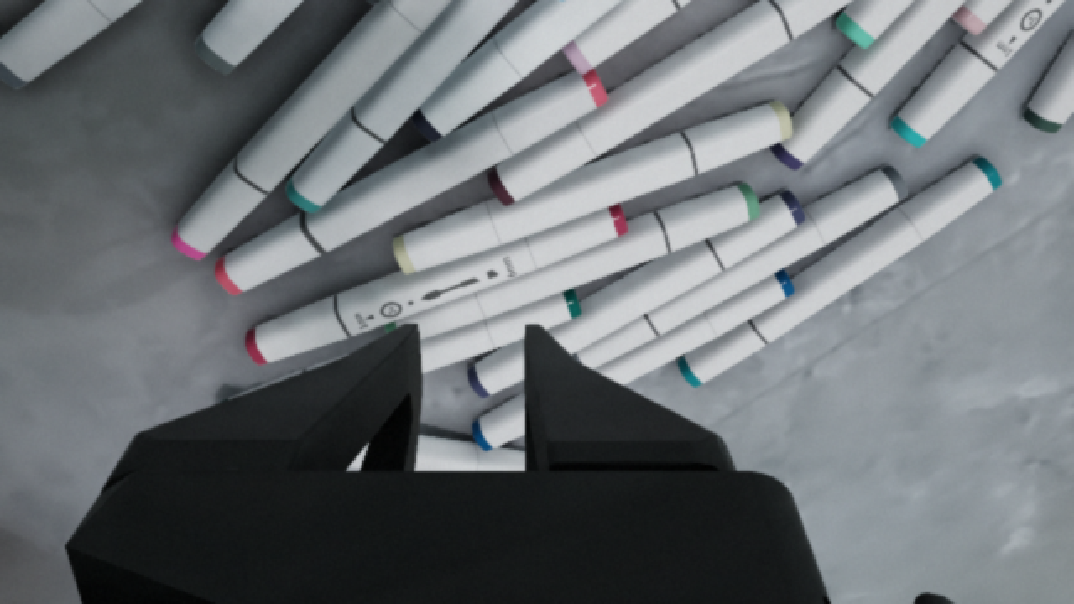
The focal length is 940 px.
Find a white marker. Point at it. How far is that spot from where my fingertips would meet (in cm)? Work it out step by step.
Where the fingertips would meet: at (473, 353), depth ≈ 17.6 cm
White marker: at (373, 208), depth ≈ 32.8 cm
Ahead = object depth - fingertip depth = 32.8 - 17.6 = 15.2 cm
Right of the fingertips ≈ -4.5 cm
Down from the fingertips ≈ -4.2 cm
Total distance = sqrt(ahead^2 + right^2 + down^2) = sqrt(15.2^2 + (-4.5)^2 + (-4.2)^2) = 16.4 cm
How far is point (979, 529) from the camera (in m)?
0.572
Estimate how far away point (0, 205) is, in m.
0.316
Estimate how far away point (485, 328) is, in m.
0.374
